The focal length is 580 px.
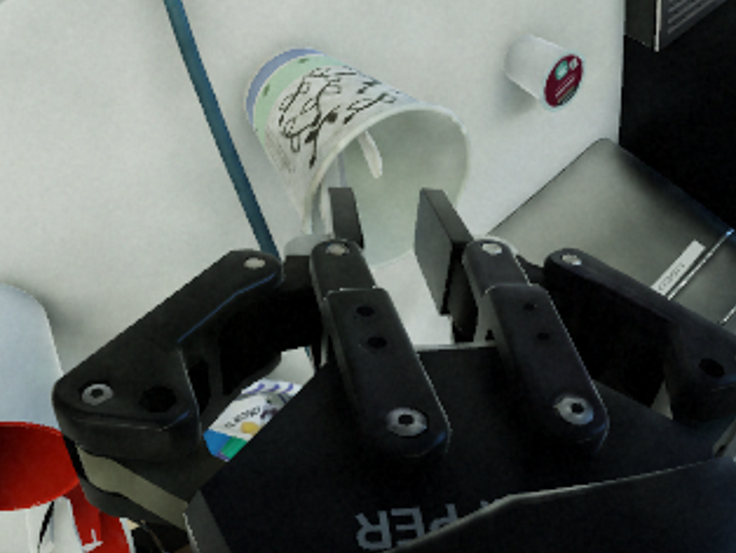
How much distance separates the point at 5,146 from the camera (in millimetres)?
251

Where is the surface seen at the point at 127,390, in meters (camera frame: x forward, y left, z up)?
(0.083, 0.036, -0.018)

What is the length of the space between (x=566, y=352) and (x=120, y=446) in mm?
73

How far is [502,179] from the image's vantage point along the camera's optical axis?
0.489 m

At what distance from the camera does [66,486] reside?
0.926ft

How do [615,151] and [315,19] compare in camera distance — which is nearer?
[315,19]

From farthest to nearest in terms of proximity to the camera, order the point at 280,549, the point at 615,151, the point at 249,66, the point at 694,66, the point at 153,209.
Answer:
the point at 615,151
the point at 694,66
the point at 153,209
the point at 249,66
the point at 280,549

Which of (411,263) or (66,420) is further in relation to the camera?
(411,263)

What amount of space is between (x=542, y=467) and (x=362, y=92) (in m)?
0.199

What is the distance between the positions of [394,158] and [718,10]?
0.397 m

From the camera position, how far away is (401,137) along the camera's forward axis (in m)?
0.302

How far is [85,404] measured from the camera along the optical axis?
0.259 ft

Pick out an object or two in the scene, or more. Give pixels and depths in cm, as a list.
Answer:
- blue cable (240, 179): 27.0 cm

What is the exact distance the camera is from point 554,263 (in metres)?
0.128

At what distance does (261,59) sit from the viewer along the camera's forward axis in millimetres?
299

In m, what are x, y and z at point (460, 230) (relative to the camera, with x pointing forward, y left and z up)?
(0.147, -0.024, 0.011)

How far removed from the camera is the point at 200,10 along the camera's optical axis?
0.858 ft
